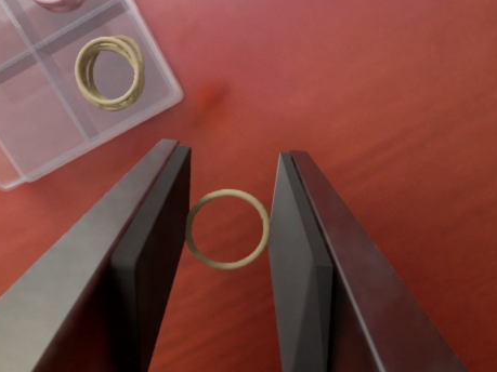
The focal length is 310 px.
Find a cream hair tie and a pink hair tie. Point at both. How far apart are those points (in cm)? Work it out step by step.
Cream hair tie: pixel (251, 256), depth: about 7.6 cm
Pink hair tie: pixel (61, 0), depth: about 9.4 cm
Gap across the image: about 9.0 cm
Depth gap = 9.4 - 7.6 = 1.8 cm
Straight-line distance = sqrt(gap across the image^2 + depth gap^2) = sqrt(9.0^2 + 1.8^2) = 9.2 cm
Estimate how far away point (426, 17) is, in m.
0.105
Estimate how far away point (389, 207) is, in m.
0.117
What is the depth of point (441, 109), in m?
0.110
